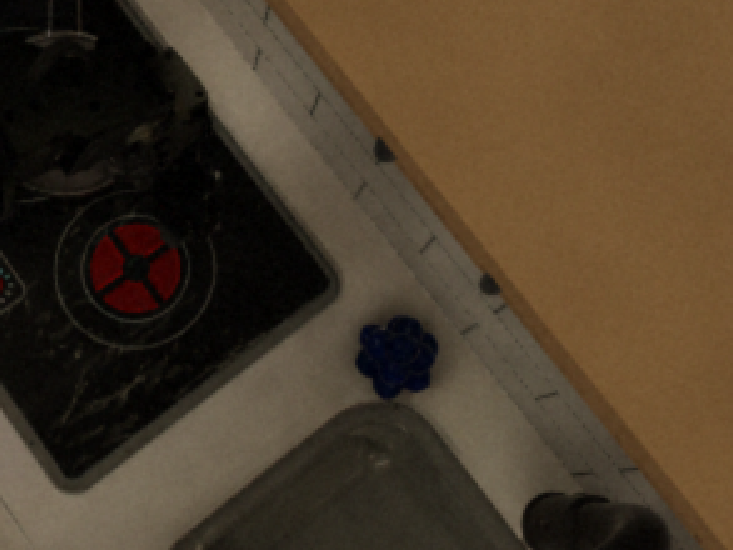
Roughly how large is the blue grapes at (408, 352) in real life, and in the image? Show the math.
Physical size: about 4.7 cm
Edge pixels: (358, 369), (437, 344)
Size in pixels = sqrt((437 - 358)^2 + (369 - 344)^2) = 83 px
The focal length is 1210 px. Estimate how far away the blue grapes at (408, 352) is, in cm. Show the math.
Distance = focal length * physical size / size in pixels = 1210 * 4.7 / 83 = 68.5 cm
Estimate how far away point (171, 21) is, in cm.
73.6
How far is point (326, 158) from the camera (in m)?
0.714
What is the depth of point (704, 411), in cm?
25.7
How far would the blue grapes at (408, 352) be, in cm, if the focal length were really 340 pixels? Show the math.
Distance = focal length * physical size / size in pixels = 340 * 4.7 / 83 = 19.3 cm
